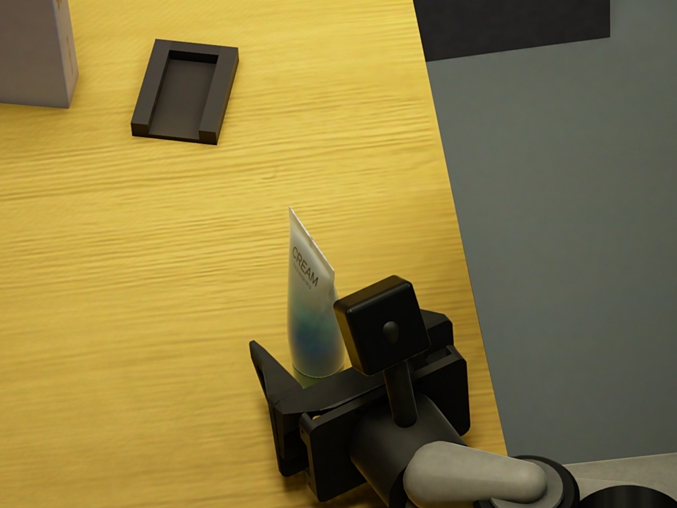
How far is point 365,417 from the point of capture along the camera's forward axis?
1351mm

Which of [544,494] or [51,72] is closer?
[544,494]

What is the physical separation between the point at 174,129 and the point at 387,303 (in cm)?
33.9

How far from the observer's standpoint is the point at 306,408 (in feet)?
4.429

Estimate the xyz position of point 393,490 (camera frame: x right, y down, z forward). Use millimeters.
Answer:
(30, 130, 1331)

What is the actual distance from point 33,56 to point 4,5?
0.157 feet

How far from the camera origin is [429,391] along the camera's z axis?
4.491ft

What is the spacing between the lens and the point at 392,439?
133.6 centimetres

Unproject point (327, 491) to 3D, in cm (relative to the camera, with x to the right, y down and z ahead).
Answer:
(-0.6, 13.5, 137.7)

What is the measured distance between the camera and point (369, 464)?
1.345m

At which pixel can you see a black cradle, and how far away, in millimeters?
(193, 101), 1605 millimeters

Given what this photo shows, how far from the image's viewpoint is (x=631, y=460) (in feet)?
6.826

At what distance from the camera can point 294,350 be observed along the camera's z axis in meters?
1.422

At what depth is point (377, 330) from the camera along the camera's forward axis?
1.299 m

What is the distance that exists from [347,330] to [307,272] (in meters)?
0.082

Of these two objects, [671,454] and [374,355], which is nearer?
[374,355]

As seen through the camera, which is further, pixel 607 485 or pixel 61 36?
pixel 61 36

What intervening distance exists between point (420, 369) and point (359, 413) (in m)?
0.044
